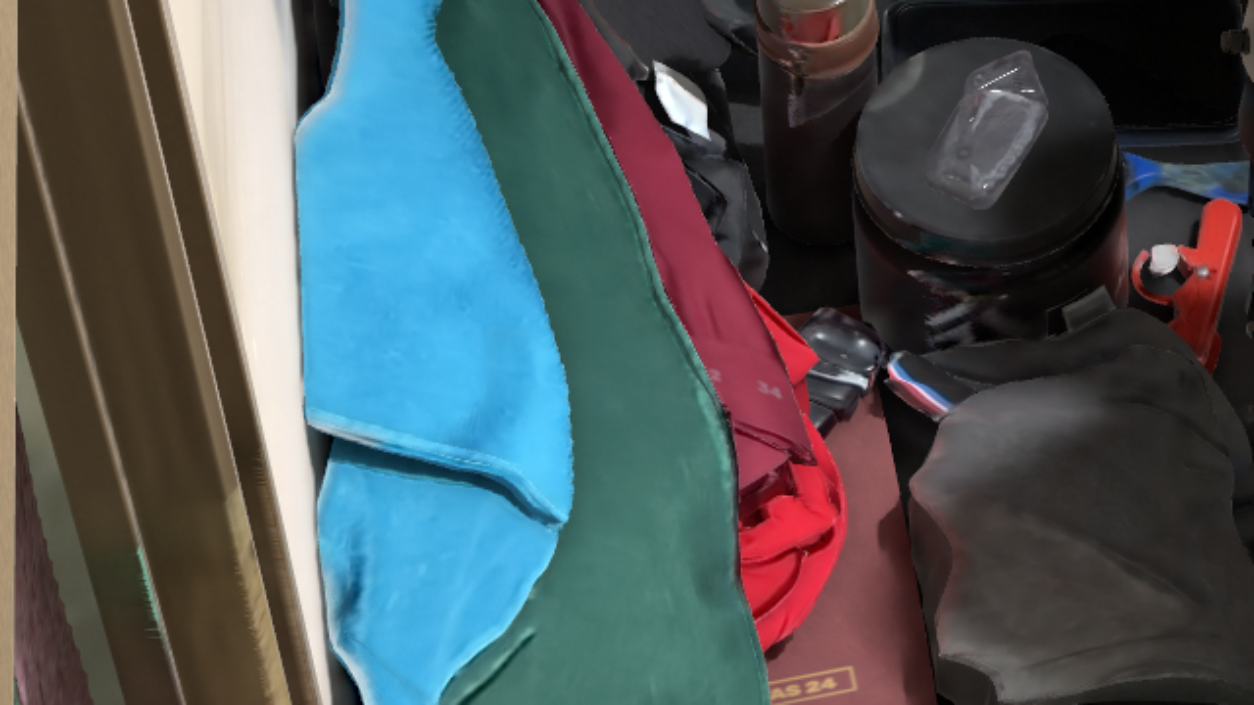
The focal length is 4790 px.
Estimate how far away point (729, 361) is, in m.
2.078
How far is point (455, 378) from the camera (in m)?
2.014
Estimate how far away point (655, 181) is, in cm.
213.7
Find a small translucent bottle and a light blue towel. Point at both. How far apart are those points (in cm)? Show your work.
Small translucent bottle: pixel (984, 147), depth ~ 209.6 cm
Light blue towel: pixel (435, 292), depth ~ 203.5 cm
Offset in the image plane ~ 24.6 cm
Depth offset = 209.6 - 203.5 = 6.1 cm
Distance = sqrt(offset in the image plane**2 + depth offset**2) = sqrt(24.6**2 + 6.1**2) = 25.3 cm
